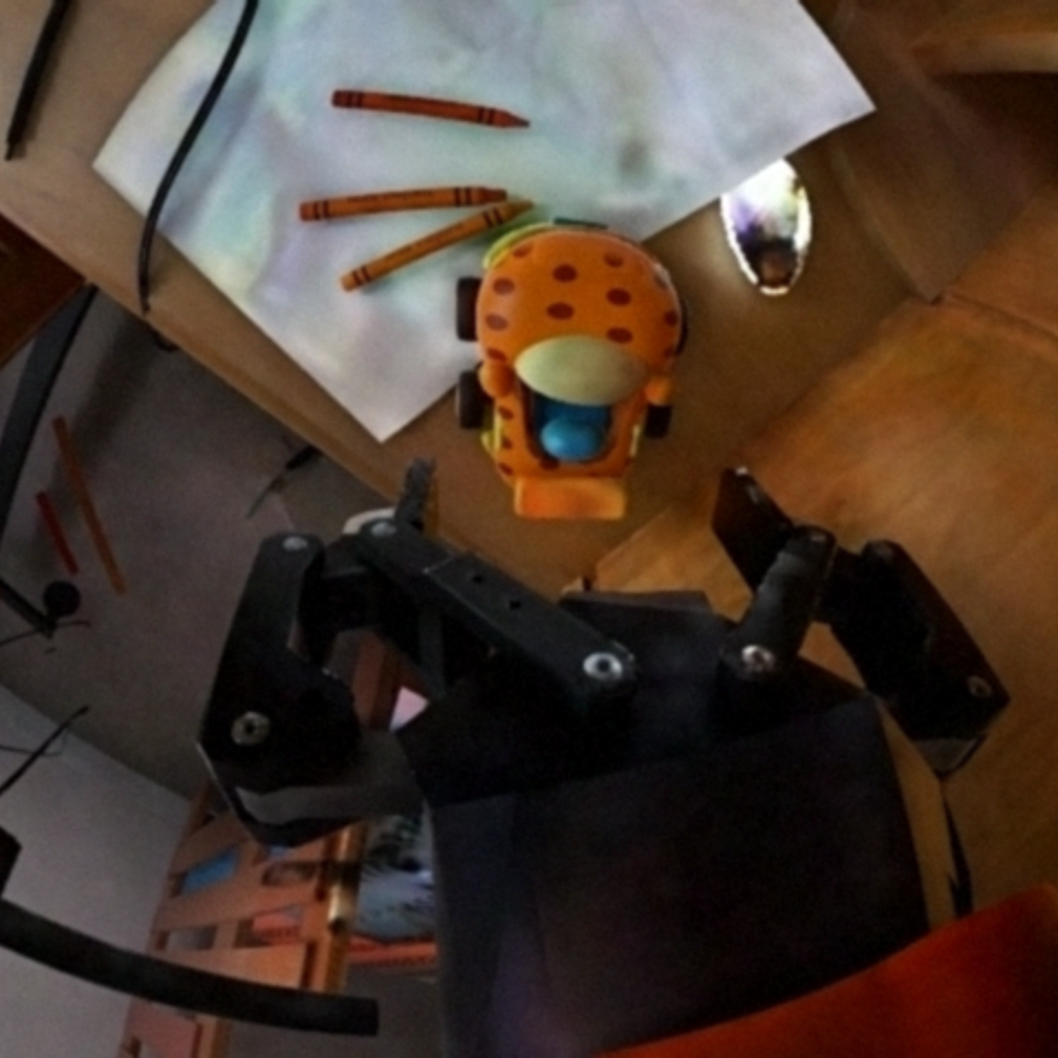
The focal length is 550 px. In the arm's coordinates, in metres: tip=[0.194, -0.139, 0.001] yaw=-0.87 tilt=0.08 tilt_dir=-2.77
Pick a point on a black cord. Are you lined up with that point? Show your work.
Black cord: pixel (228, 58)
Where the gripper would land: (558, 402)
Error right in the picture ≈ -0.142 m
Error up in the picture ≈ 0.154 m
Picture right, in the arm's axes = (cos(yaw), sin(yaw)) = (cos(-0.87), sin(-0.87)) = (0.645, -0.764)
Picture up, in the arm's axes = (-sin(yaw), cos(yaw)) = (0.764, 0.645)
Move = error right × picture right + error up × picture up = -0.142 × (0.645, -0.764) + 0.154 × (0.764, 0.645) = (0.026, 0.208) m
Target = tip + move = (0.194, -0.139) + (0.026, 0.208) = (0.220, 0.069) m
Length of the move = √(0.026² + 0.208²) = 0.210 m
Lined up (within 0.02 m)? 0.210 ≥ 0.02, so no
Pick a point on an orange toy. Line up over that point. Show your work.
Orange toy: pixel (587, 303)
Where the gripper would land: (558, 402)
Error right in the picture ≈ 0.005 m
Error up in the picture ≈ 0.045 m
Picture right, in the arm's axes = (cos(yaw), sin(yaw)) = (cos(-0.87), sin(-0.87)) = (0.645, -0.764)
Picture up, in the arm's axes = (-sin(yaw), cos(yaw)) = (0.764, 0.645)
Move = error right × picture right + error up × picture up = 0.005 × (0.645, -0.764) + 0.045 × (0.764, 0.645) = (0.038, 0.025) m
Target = tip + move = (0.194, -0.139) + (0.038, 0.025) = (0.232, -0.114) m
Length of the move = √(0.038² + 0.025²) = 0.045 m
Lined up before moving (within 0.02 m)? 0.045 ≥ 0.02, so no
